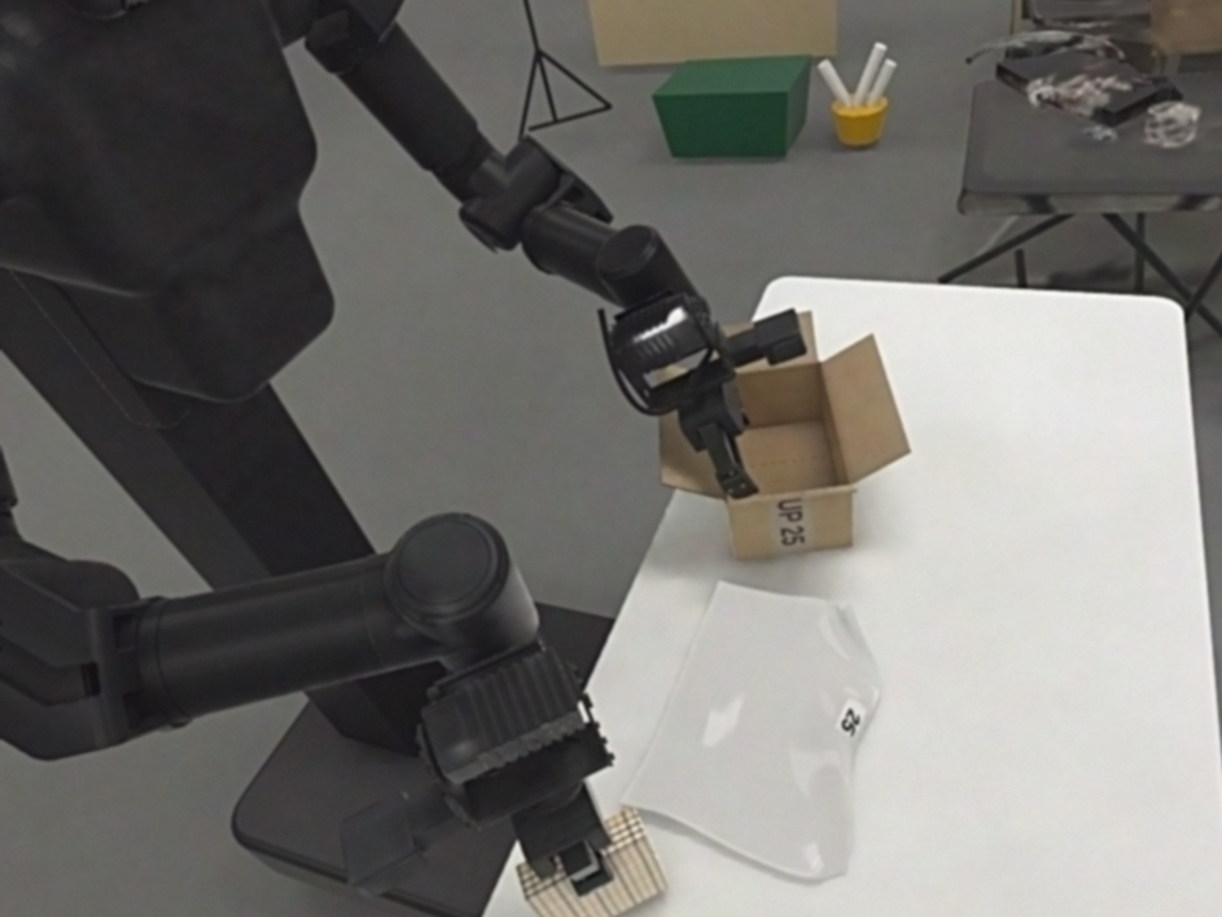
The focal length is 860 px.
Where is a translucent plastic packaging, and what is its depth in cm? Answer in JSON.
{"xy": [729, 721], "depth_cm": 84.5}
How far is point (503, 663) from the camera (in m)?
0.522
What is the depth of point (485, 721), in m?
0.501
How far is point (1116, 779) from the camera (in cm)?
76.1
